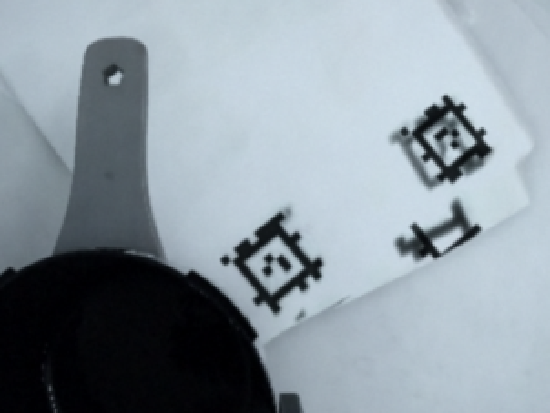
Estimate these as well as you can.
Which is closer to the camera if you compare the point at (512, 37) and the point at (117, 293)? The point at (117, 293).
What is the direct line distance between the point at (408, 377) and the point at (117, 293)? Approximately 154 millimetres.
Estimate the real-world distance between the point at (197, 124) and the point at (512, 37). Approximately 186 millimetres.
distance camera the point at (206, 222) Approximately 301 millimetres.
